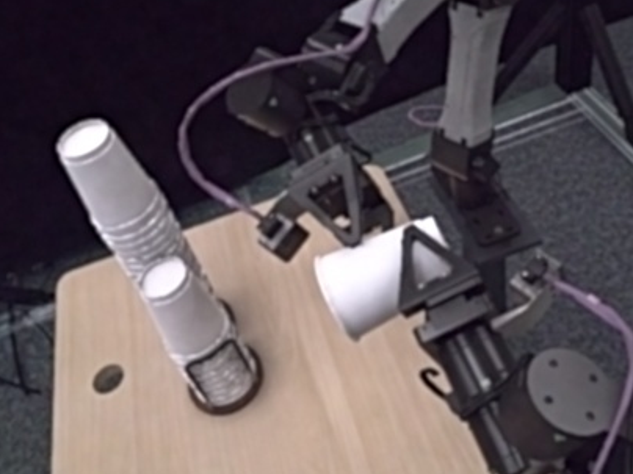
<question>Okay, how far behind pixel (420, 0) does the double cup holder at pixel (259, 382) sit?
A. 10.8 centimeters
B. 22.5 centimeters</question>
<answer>B</answer>
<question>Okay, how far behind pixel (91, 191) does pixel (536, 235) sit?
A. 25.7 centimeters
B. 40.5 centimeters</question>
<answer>A</answer>
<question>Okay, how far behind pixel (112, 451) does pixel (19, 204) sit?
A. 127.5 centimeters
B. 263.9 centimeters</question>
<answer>A</answer>
